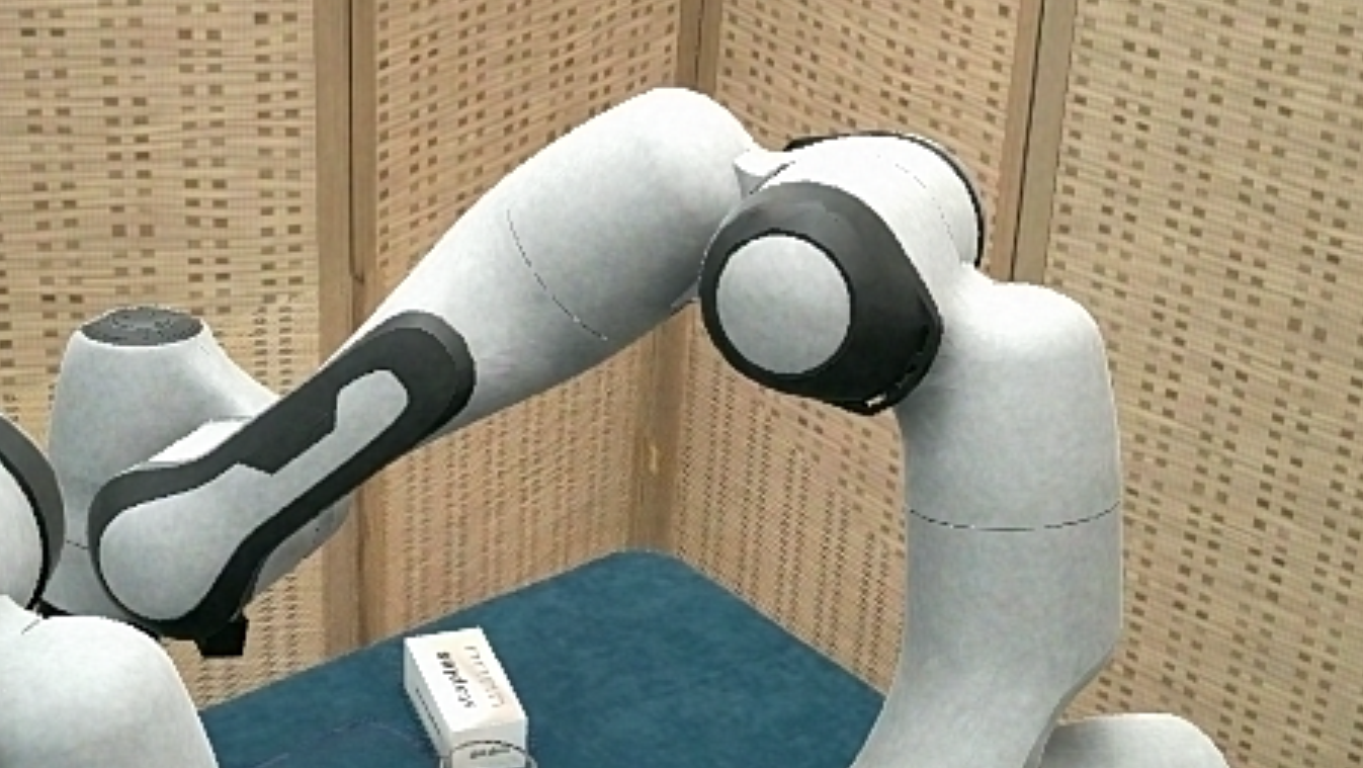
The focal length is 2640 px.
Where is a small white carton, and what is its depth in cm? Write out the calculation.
Position in the image: (465, 699)
Edge pixels: (421, 716), (503, 674)
Apparent span = √((503 − 421)² + (716 − 674)²) = 92 px
Physical span ≈ 7.3 cm
Distance from the camera = focal length × physical span ÷ apparent span = 2640 × 7.3 ÷ 92 = 209.5 cm
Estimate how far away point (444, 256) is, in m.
1.371
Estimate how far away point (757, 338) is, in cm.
125.2
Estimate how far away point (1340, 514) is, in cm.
221.9
